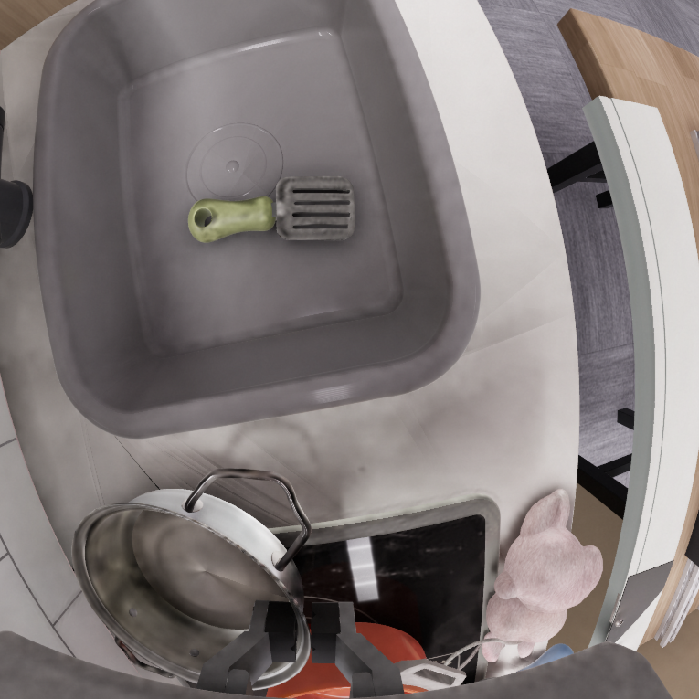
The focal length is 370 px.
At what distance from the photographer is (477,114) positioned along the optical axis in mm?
126

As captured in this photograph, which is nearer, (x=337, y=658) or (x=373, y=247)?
(x=337, y=658)

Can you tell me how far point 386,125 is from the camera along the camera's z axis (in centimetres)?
15.0

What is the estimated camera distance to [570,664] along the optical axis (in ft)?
0.206

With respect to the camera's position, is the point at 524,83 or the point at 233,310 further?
the point at 524,83

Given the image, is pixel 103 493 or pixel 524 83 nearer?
pixel 103 493

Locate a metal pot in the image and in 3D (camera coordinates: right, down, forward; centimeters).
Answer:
[191, 575], at (-6.7, 9.7, 12.9)

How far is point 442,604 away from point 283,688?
83 millimetres

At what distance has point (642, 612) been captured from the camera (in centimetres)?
19.6

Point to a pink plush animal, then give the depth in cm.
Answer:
(534, 566), 12.4 cm

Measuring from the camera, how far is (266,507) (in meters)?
0.140

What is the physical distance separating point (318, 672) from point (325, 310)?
0.566ft

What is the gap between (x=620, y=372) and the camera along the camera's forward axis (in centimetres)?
81.3

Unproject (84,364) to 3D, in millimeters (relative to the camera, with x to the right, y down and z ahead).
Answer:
(-115, 5, 134)

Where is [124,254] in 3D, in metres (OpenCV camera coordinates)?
(-0.123, -0.055, 0.176)

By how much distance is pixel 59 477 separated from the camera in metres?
0.136

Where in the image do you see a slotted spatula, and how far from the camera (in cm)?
(258, 219), 17.2 cm

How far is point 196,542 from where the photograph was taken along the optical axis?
126 mm

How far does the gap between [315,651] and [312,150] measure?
227mm

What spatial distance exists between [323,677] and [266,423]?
0.109 metres
